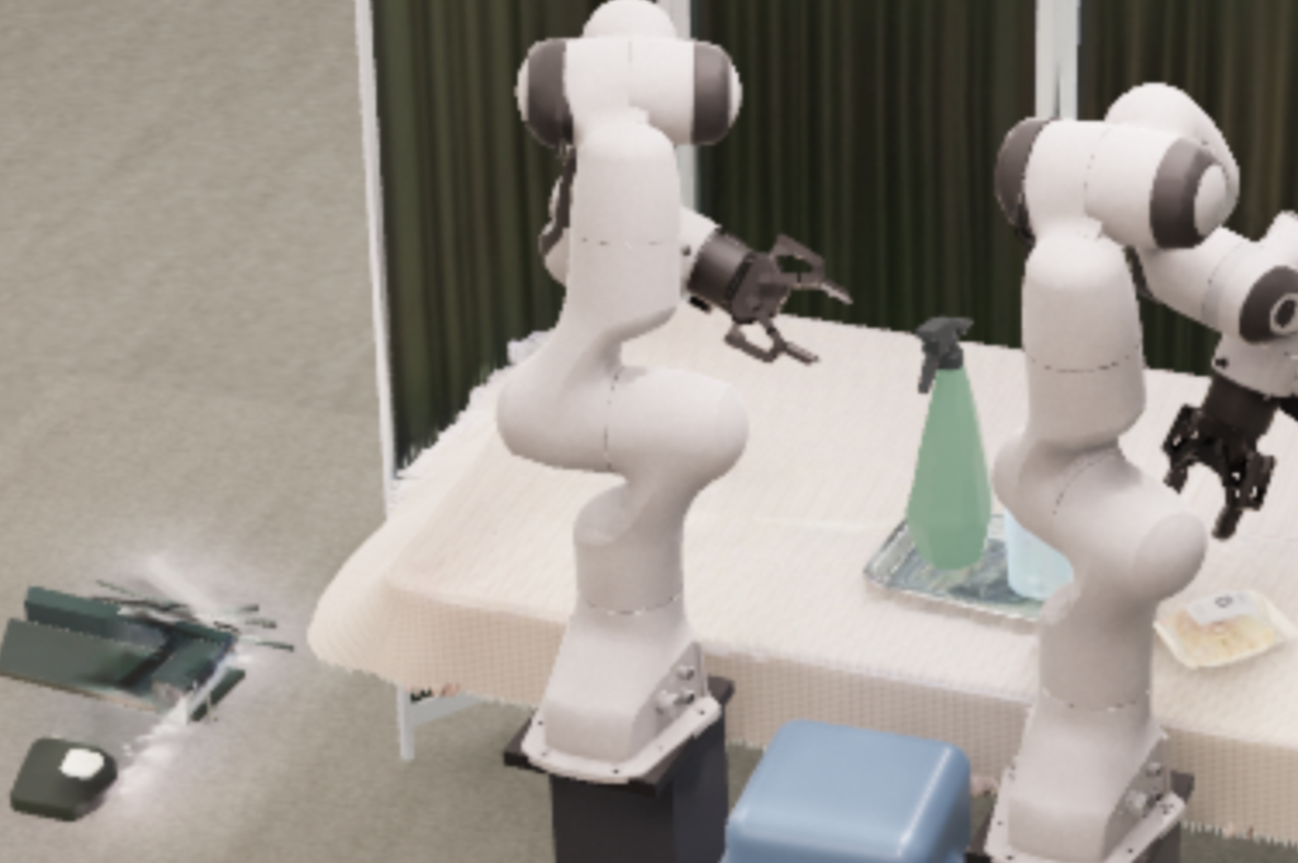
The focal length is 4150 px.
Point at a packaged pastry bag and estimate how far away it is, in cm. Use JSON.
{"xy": [1254, 616], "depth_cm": 436.3}
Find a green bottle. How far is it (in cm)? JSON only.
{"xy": [947, 502], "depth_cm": 446.8}
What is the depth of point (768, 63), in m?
5.267
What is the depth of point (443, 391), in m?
5.331
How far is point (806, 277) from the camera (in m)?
4.562
